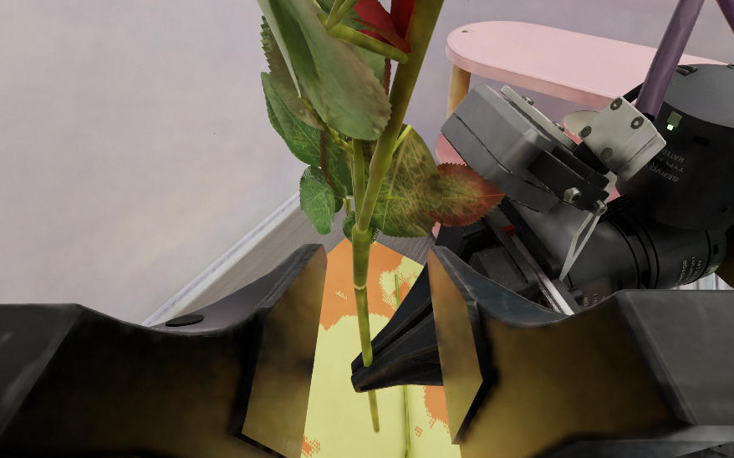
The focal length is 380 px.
| the surface at [369, 14] depth estimate | 6.4 centimeters |
| the surface at [334, 436] or the pale pink rose stem @ [402, 195] in front | The pale pink rose stem @ [402, 195] |
| depth of the surface at [700, 5] | 10.8 centimeters |
